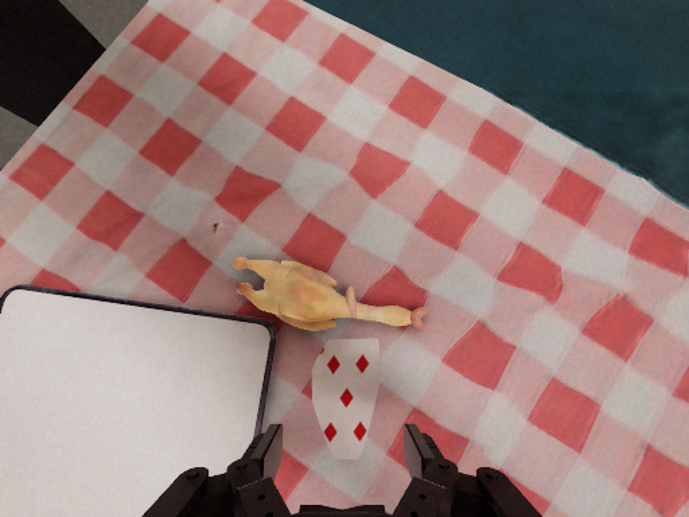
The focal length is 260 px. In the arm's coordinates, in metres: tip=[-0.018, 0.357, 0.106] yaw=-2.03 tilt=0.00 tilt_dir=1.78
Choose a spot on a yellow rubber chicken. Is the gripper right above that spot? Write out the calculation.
Yellow rubber chicken: pixel (283, 292)
Where the gripper would land: (343, 407)
Error right in the picture ≈ -0.043 m
Error up in the picture ≈ 0.088 m
Picture right, in the arm's axes = (cos(yaw), sin(yaw)) = (cos(-2.03), sin(-2.03)) = (-0.443, -0.896)
Picture up, in the arm's axes = (-sin(yaw), cos(yaw)) = (0.896, -0.443)
Move = error right × picture right + error up × picture up = -0.043 × (-0.443, -0.896) + 0.088 × (0.896, -0.443) = (0.098, 0.000) m
Target = tip + move = (-0.018, 0.357) + (0.098, 0.000) = (0.080, 0.357) m
Length of the move = √(0.098² + 0.000²) = 0.098 m
Lined up (within 0.02 m)? 0.098 ≥ 0.02, so no
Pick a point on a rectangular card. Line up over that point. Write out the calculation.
Rectangular card: pixel (358, 364)
Where the gripper would land: (343, 407)
Error right in the picture ≈ 0.012 m
Error up in the picture ≈ 0.033 m
Picture right, in the arm's axes = (cos(yaw), sin(yaw)) = (cos(-2.03), sin(-2.03)) = (-0.443, -0.896)
Picture up, in the arm's axes = (-sin(yaw), cos(yaw)) = (0.896, -0.443)
Move = error right × picture right + error up × picture up = 0.012 × (-0.443, -0.896) + 0.033 × (0.896, -0.443) = (0.024, -0.025) m
Target = tip + move = (-0.018, 0.357) + (0.024, -0.025) = (0.006, 0.332) m
Length of the move = √(0.024² + (-0.025)²) = 0.035 m
Lined up to begin with (within 0.02 m)? 0.035 ≥ 0.02, so no
